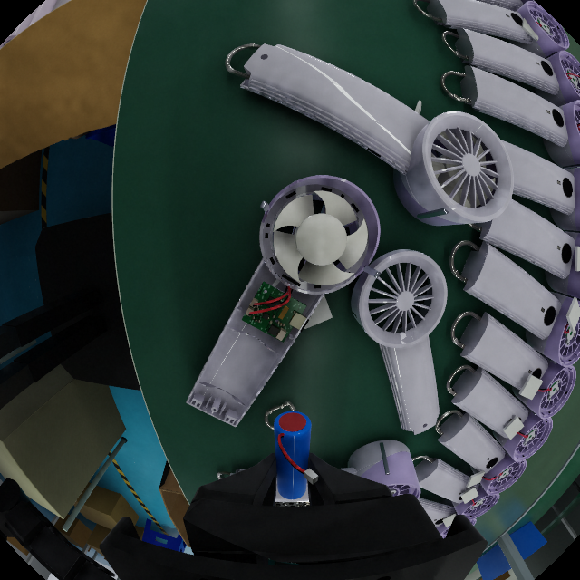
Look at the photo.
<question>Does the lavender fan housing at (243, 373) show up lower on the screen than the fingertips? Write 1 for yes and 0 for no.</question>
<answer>0.</answer>
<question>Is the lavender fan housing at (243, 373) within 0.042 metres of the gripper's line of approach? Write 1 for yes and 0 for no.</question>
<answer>0</answer>
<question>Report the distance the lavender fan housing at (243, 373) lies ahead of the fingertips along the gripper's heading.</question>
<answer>4.0 centimetres ahead.</answer>
